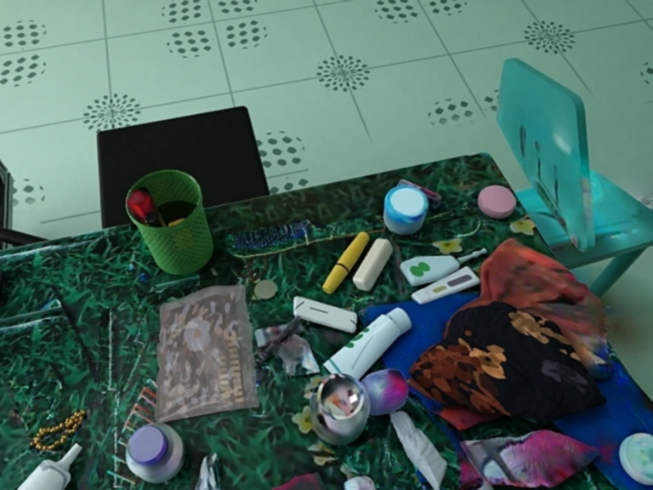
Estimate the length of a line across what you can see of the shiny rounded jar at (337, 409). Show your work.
True span ≈ 5.7 cm
Edge pixels: (310, 409), (369, 409)
Span in pixels = 369 - 310 = 59 px
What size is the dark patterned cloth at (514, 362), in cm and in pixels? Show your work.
True span ≈ 16.2 cm
Edge pixels: (434, 344), (590, 379)
Span in pixels = √((590 - 434)² + (379 - 344)²) = 160 px
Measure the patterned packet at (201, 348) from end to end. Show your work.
True span ≈ 14.8 cm
Edge pixels: (196, 291), (207, 414)
Span in pixels = √((207 - 196)² + (414 - 291)²) = 123 px
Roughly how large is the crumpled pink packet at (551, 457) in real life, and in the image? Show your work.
True span ≈ 12.6 cm
Edge pixels: (476, 468), (599, 450)
Span in pixels = √((599 - 476)² + (468 - 450)²) = 124 px
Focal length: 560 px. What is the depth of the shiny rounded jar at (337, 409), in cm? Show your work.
Depth = focal length × true span / span in pixels = 560 × 5.7 / 59 = 54.1 cm
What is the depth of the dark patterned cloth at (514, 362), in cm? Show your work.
Depth = focal length × true span / span in pixels = 560 × 16.2 / 160 = 56.7 cm
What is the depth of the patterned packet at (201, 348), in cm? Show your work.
Depth = focal length × true span / span in pixels = 560 × 14.8 / 123 = 67.4 cm
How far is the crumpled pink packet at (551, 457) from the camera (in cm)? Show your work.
Depth = focal length × true span / span in pixels = 560 × 12.6 / 124 = 56.9 cm
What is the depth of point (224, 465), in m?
0.570
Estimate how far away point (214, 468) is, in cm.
55.9
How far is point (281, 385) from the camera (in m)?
0.615
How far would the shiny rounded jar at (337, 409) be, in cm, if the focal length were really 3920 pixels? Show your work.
Depth = focal length × true span / span in pixels = 3920 × 5.7 / 59 = 378.7 cm
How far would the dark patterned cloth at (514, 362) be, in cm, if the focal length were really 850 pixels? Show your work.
Depth = focal length × true span / span in pixels = 850 × 16.2 / 160 = 86.1 cm
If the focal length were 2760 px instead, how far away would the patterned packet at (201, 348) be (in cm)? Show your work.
Depth = focal length × true span / span in pixels = 2760 × 14.8 / 123 = 332.1 cm
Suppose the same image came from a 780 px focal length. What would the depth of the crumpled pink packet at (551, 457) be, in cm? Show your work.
Depth = focal length × true span / span in pixels = 780 × 12.6 / 124 = 79.3 cm
